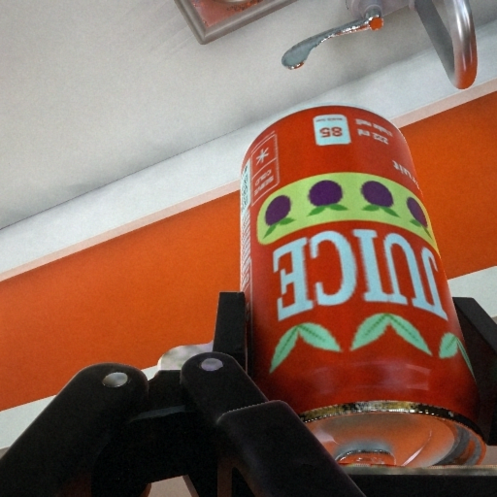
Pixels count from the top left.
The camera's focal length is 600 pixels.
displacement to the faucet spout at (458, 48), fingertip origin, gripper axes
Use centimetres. 13.7 cm right, 7.1 cm up and 32.4 cm forward
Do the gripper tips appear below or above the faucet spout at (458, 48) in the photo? below
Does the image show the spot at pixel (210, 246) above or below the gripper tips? above
